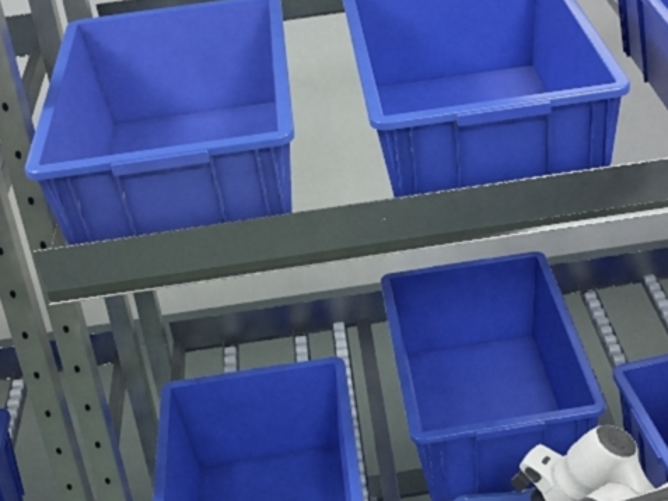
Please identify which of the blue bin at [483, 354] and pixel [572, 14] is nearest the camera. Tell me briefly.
The nearer one is pixel [572, 14].
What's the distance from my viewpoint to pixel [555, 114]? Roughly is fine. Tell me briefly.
1.6 m.
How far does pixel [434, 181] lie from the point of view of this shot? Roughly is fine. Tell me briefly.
1.6 m or so.
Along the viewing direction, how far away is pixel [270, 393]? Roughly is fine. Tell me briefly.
Close to 2.3 m.
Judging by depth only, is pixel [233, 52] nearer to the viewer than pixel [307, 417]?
yes
